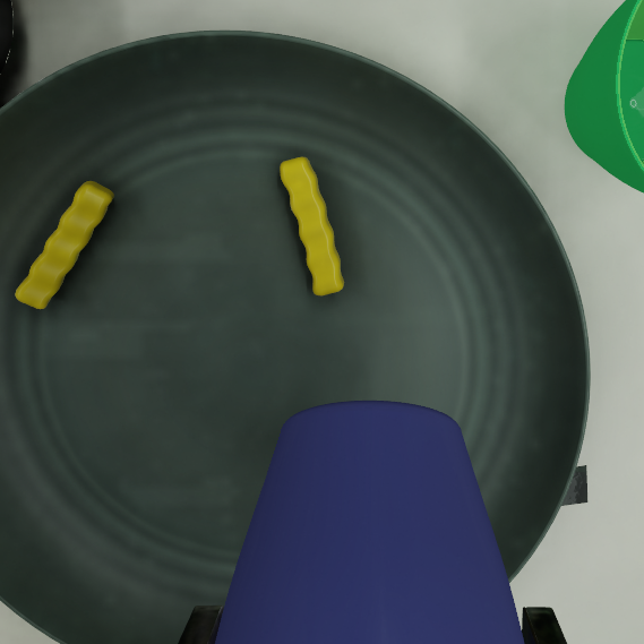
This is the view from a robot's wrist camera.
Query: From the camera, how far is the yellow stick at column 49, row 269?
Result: 216 mm
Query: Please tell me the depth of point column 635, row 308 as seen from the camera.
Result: 221 mm
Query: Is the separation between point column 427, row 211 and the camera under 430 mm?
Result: Yes
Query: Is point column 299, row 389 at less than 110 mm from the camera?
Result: No
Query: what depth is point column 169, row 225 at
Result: 220 mm
